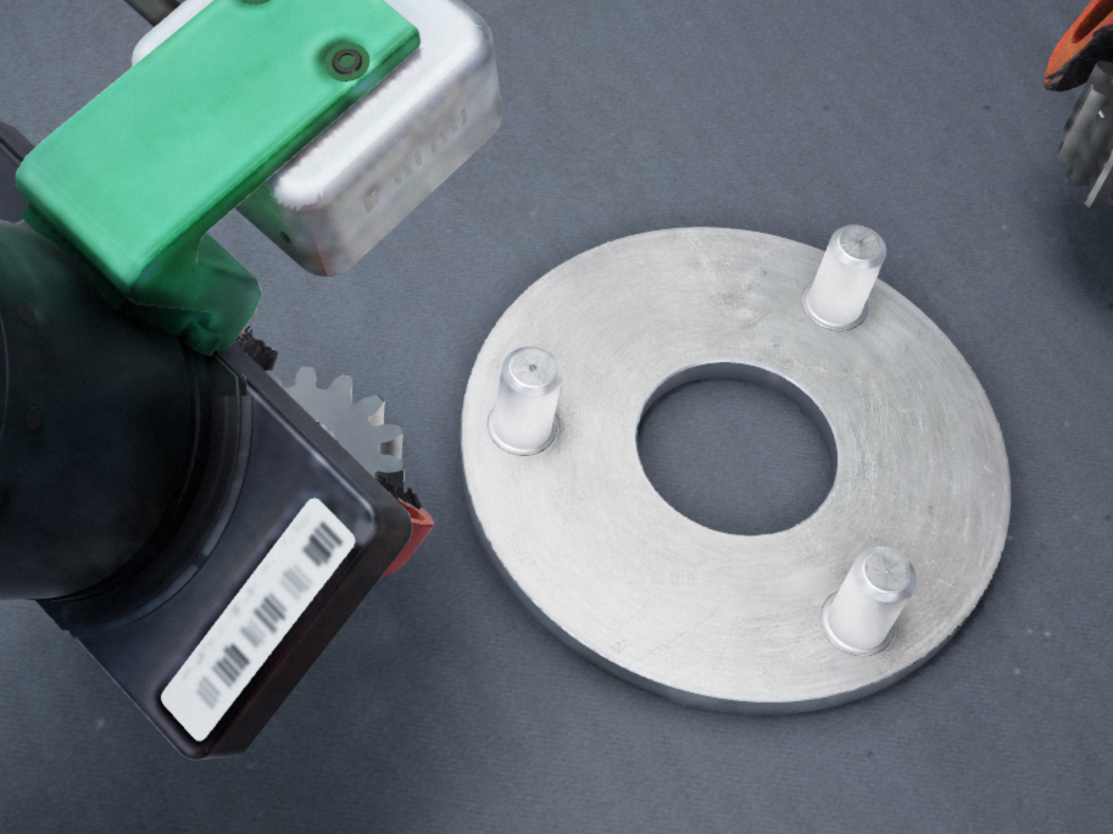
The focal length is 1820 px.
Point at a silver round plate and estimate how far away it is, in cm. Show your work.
Location: (855, 334)
Opposite edges: (461, 474), (1009, 466)
Apparent span = √((1009 - 461)² + (474 - 466)²) = 548 px
Physical span ≈ 13.7 cm
Distance from the camera = focal length × physical span / apparent span = 1820 × 13.7 / 548 = 45.5 cm
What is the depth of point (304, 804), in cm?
39.9
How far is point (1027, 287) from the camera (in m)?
0.495
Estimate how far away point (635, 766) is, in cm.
41.1
